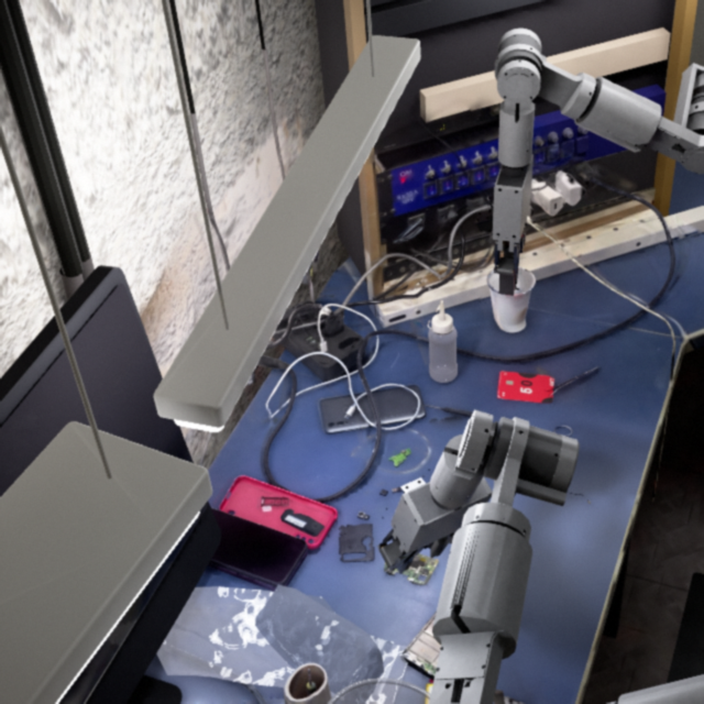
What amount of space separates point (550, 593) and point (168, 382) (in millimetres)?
726

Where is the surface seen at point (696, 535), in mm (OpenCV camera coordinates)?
(752, 399, 2572)

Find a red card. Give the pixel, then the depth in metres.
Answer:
[529,388], 1.806 metres

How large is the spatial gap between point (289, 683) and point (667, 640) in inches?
50.20

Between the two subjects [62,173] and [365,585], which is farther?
[365,585]

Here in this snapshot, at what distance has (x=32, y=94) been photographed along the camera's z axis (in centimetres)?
129.2

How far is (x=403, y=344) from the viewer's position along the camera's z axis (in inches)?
75.04

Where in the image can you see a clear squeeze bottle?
(448, 371)

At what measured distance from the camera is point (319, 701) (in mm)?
1344

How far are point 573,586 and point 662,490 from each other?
3.947ft

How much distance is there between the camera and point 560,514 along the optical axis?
1630mm

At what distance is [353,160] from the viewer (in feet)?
4.09

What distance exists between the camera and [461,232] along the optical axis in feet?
6.13

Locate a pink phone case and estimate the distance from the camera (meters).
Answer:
(249, 492), 1.696 meters

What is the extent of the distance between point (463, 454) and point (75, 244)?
0.59m

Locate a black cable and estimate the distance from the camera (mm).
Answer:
(343,492), 1675 mm

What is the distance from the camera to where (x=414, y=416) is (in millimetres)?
1770

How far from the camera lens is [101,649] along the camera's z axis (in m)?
1.29

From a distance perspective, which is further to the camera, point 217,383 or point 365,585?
point 365,585

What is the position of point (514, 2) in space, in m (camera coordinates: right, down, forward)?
(0.234, -0.503, 1.699)

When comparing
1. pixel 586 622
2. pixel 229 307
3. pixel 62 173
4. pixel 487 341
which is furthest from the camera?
pixel 487 341

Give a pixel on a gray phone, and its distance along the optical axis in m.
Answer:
(333,410), 1.798 m
